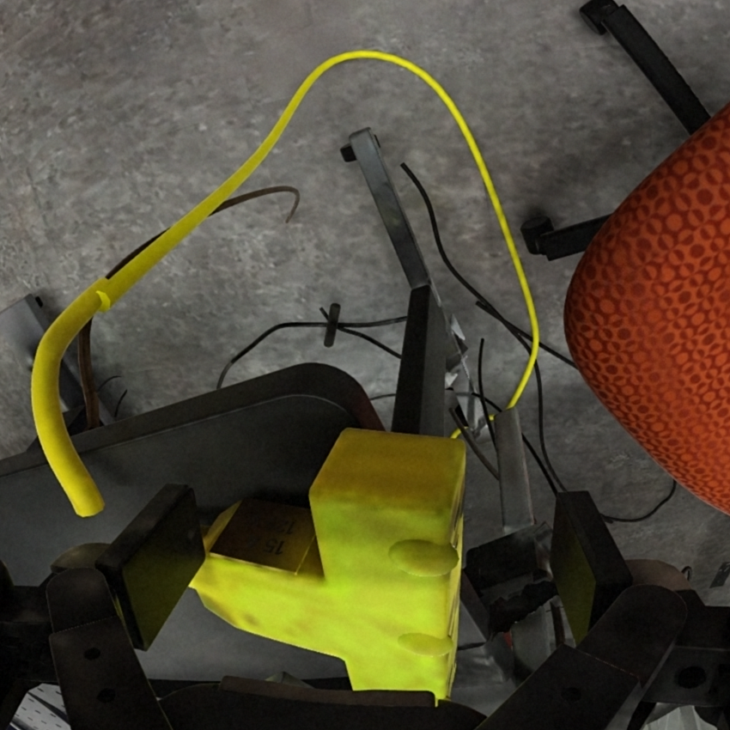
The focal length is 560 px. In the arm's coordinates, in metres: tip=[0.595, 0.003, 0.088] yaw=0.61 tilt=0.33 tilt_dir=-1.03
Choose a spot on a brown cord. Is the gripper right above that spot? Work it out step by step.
Brown cord: pixel (90, 398)
Spot straight below the gripper: (380, 486)
Gap right in the picture: about -0.130 m
Gap up in the picture: about -0.018 m (as if seen from straight overhead; perspective puts the point's pixel above the landing spot)
Picture right, in the arm's axes = (cos(yaw), sin(yaw)) = (cos(0.61), sin(0.61)) = (0.820, 0.573)
Picture up, in the arm's axes = (-sin(yaw), cos(yaw)) = (-0.573, 0.820)
Move = gap right * picture right + gap up * picture up = -0.130 * (0.820, 0.573) + (-0.018) * (-0.573, 0.820) = (-0.096, -0.089) m
Target = tip + move = (0.595, 0.003) + (-0.096, -0.089) = (0.499, -0.086) m
Length of the move = sqrt((-0.096)^2 + (-0.089)^2) = 0.131 m
Lined up (within 0.02 m)? 0.131 >= 0.02, so no
